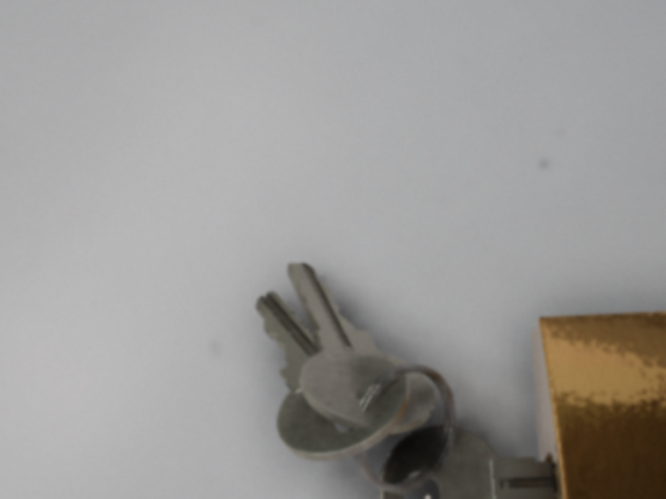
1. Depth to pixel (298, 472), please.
17.5 centimeters.
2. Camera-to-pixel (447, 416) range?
16.6 centimeters.
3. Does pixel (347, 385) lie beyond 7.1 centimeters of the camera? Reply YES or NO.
YES.
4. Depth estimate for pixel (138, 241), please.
19.3 centimeters.
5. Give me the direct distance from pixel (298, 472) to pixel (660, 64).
9.8 centimeters.
